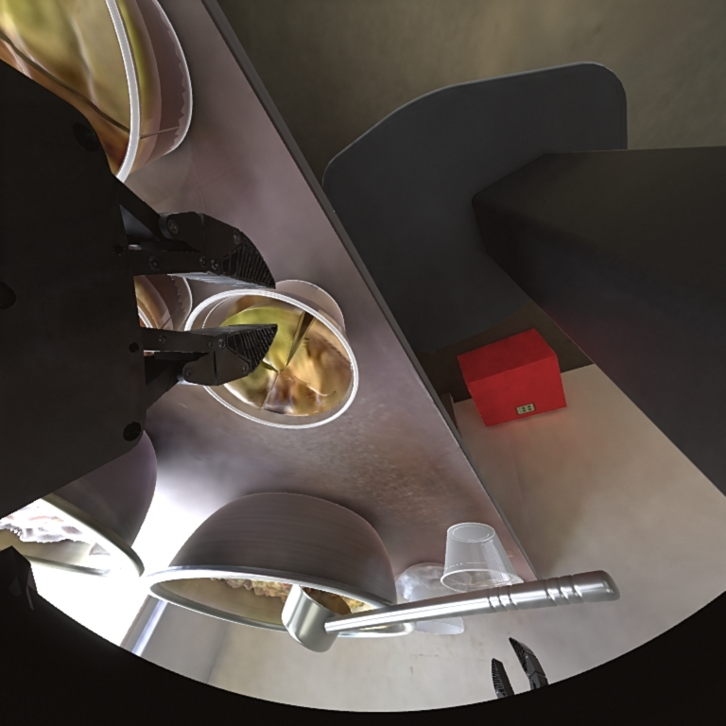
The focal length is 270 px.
For my depth test, please say which of the long steel ladle at x=309, y=613 and the filled clear container at x=124, y=173 is the farther object.
1. the filled clear container 2. the long steel ladle
2
Please tell me the depth of the red box at x=499, y=372 as seen from the camera.
1. 201 cm 2. 98 cm 3. 140 cm
2
For the log: distance between the filled clear container at x=124, y=173 and the red box at x=499, y=372?
1. 106 cm 2. 60 cm
1
Need depth of pixel x=649, y=169 from the camera.
1. 17 cm 2. 10 cm 3. 48 cm 4. 28 cm
4
what's the real distance pixel x=501, y=266 to the long steel ladle at x=309, y=613
1. 206 cm 2. 76 cm 3. 125 cm 4. 46 cm
2
